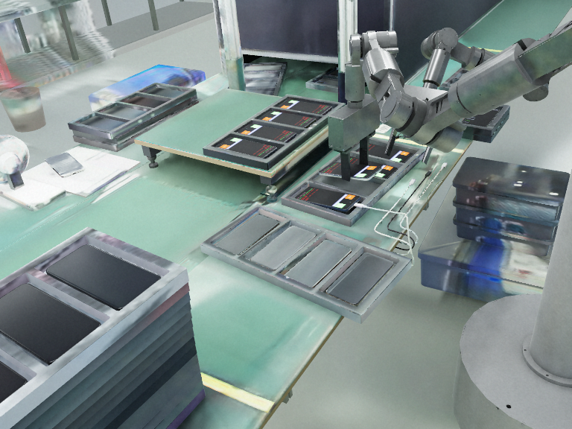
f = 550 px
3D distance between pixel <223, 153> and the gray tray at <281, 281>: 0.45 m
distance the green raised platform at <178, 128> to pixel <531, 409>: 1.20 m
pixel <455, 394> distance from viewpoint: 1.56 m
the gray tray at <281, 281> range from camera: 1.12 m
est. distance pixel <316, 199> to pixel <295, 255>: 0.24 m
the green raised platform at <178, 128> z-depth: 1.63 m
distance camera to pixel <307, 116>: 1.60 m
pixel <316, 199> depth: 1.38 m
